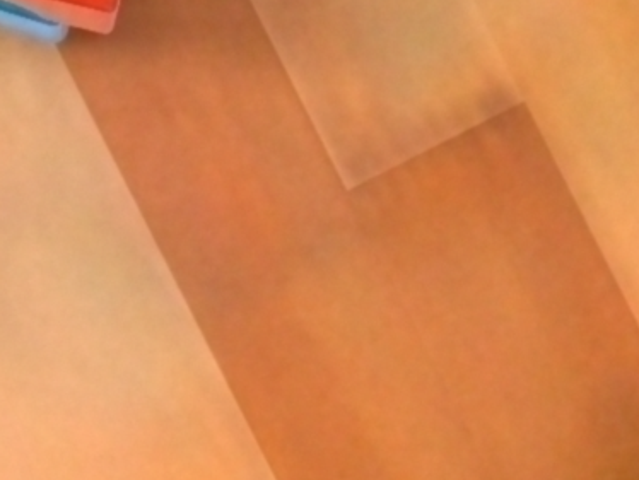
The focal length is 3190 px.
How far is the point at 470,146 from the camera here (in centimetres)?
48.4

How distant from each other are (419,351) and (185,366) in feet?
0.116

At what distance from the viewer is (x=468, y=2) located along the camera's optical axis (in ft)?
1.592

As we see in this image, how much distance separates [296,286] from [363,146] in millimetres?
24

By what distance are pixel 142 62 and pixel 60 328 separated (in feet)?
0.138

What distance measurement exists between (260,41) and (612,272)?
6.4 cm

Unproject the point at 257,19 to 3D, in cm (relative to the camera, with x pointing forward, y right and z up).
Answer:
(48.3, -0.9, 3.3)

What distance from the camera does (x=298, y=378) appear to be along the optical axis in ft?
1.576

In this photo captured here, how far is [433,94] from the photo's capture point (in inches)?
19.06

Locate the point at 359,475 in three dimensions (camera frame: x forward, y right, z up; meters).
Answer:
(0.480, 0.006, -0.036)

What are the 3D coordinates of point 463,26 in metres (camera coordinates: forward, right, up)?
(0.485, 0.022, 0.032)

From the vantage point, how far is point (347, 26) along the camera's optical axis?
0.484 meters

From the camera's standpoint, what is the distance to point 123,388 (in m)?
0.478

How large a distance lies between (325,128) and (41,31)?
4.7 centimetres

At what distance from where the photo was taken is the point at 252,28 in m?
0.483

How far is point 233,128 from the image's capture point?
0.482 m

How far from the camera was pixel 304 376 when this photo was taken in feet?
1.576
